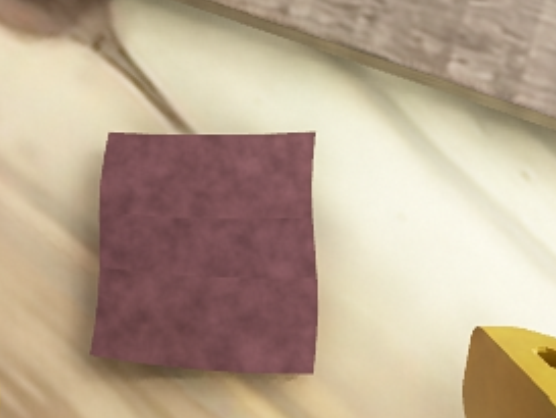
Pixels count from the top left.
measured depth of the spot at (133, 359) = 0.125 m
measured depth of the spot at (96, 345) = 0.125 m
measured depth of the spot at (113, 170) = 0.130 m
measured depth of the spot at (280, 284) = 0.129 m
